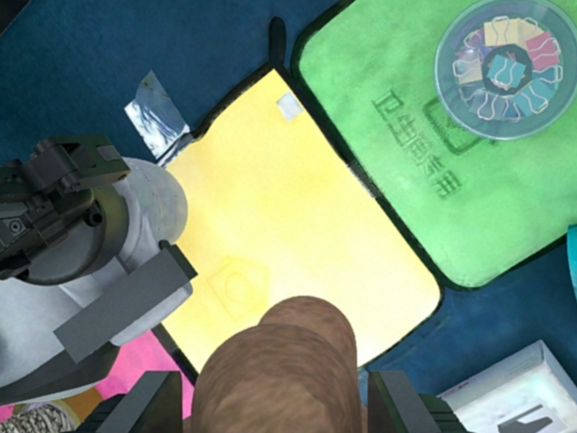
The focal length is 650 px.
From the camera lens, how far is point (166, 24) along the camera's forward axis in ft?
2.145

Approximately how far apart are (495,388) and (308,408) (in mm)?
508

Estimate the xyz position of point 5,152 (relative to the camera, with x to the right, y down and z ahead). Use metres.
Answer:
(-0.326, -0.074, 0.751)

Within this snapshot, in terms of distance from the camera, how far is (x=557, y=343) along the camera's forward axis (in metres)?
0.598

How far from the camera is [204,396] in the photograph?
0.118 metres

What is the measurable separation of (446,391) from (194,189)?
1.071 feet

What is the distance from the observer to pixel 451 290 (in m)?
0.619

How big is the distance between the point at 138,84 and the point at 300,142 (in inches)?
7.29

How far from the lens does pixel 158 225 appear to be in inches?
17.58

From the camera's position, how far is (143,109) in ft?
2.238

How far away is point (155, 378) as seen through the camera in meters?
0.125

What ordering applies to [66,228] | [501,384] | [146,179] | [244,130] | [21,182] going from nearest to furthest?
[21,182] < [66,228] < [146,179] < [501,384] < [244,130]

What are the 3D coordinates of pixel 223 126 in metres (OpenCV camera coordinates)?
(-0.066, -0.091, 0.655)

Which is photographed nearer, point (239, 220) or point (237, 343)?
point (237, 343)

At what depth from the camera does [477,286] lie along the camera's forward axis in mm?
607

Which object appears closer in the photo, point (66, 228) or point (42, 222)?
point (42, 222)

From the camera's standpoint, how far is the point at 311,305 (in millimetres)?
195

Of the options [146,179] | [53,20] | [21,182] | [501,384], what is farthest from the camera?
[53,20]

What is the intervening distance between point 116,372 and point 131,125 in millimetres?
292

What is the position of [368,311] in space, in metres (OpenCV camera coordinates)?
(0.079, 0.095, 0.647)

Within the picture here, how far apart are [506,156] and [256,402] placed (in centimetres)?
51.2

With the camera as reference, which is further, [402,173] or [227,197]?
[227,197]

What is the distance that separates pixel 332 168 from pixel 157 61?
0.694ft
